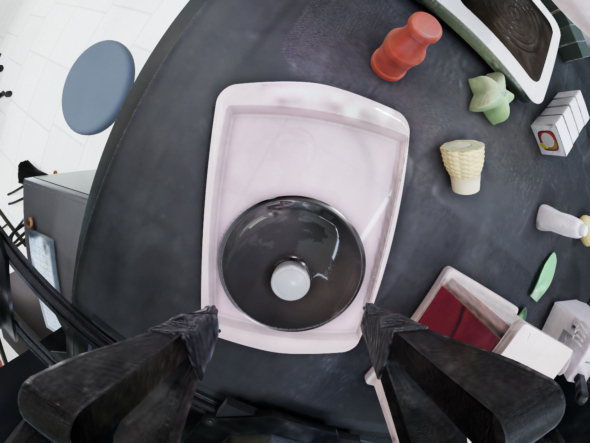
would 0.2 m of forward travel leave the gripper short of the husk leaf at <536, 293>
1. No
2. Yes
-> 1.
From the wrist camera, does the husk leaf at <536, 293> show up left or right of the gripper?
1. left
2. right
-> 2.
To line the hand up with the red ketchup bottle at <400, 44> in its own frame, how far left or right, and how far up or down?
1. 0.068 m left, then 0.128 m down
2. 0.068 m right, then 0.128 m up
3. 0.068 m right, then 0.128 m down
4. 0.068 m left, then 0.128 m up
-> 2.
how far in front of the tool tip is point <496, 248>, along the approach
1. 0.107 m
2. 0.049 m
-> 1.
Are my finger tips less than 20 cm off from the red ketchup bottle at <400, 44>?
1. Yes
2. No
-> 1.
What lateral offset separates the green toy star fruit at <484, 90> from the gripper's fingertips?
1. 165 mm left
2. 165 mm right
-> 2.
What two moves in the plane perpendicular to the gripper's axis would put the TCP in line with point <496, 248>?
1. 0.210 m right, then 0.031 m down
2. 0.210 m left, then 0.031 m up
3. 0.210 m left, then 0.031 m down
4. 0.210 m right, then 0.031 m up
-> 1.
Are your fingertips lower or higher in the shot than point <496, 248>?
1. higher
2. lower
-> 2.
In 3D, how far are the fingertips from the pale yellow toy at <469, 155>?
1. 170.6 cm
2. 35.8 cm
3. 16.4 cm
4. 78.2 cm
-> 3.
